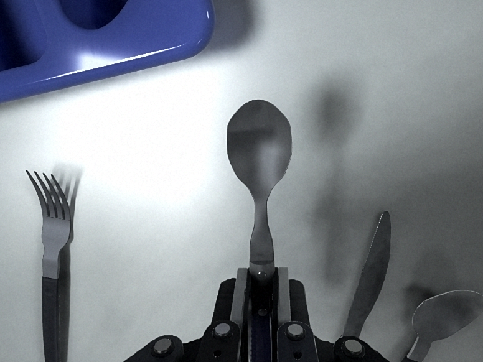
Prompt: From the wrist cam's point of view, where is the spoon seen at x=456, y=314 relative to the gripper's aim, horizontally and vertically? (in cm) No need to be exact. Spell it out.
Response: Right fourteen centimetres, down seven centimetres.

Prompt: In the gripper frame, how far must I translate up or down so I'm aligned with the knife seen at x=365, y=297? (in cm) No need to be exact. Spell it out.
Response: Down six centimetres.

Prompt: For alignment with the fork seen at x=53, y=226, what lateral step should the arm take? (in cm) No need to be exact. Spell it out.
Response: Left fifteen centimetres.

